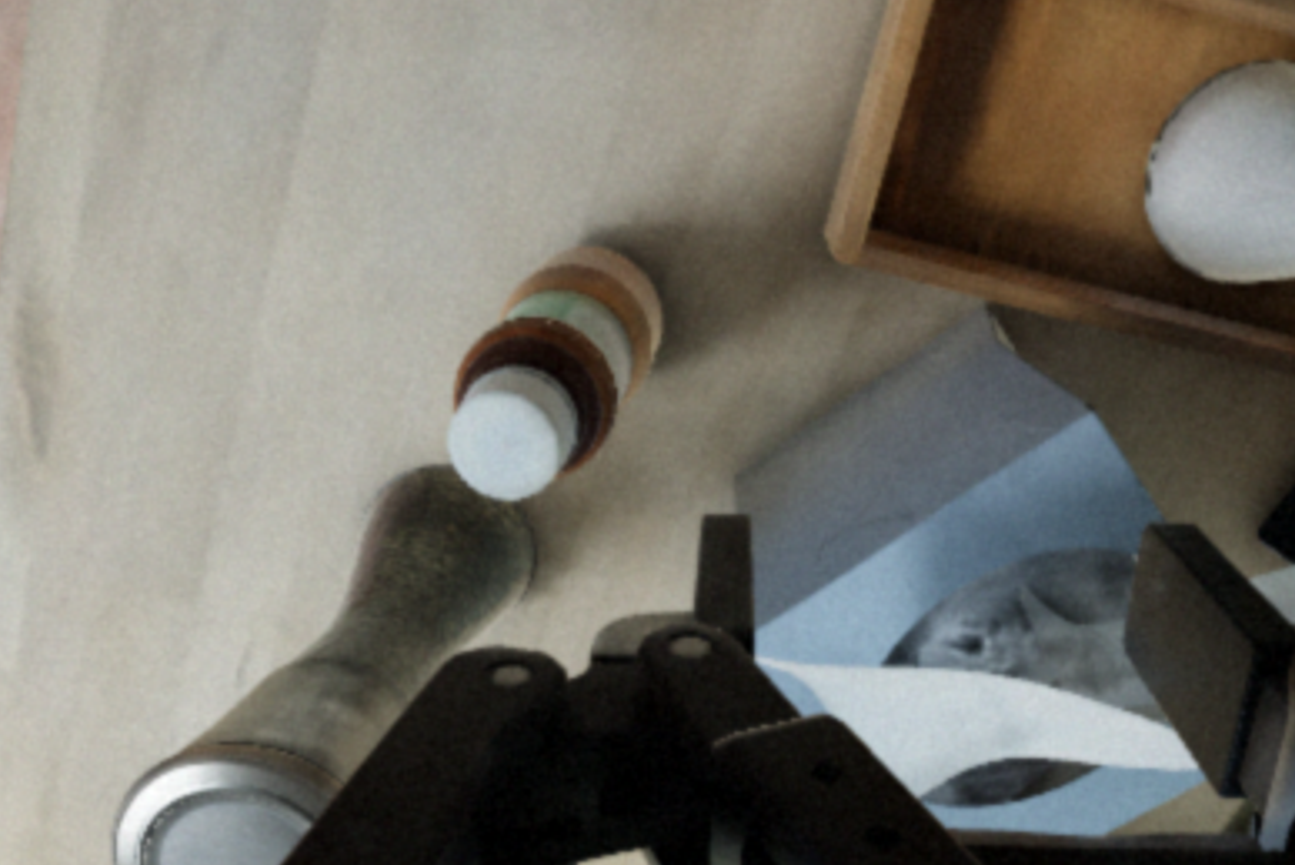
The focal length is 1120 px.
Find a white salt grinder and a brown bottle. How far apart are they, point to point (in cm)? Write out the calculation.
White salt grinder: at (1236, 212), depth ≈ 32.5 cm
Brown bottle: at (615, 325), depth ≈ 33.6 cm
Difference in the image plane ≈ 18.4 cm
Depth difference = 33.6 − 32.5 = 1.1 cm
Total distance = √(difference in the image plane² + depth difference²) = √(18.4² + 1.1²) = 18.4 cm
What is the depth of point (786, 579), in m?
0.312
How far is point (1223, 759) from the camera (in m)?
0.135
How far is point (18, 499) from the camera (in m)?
0.437
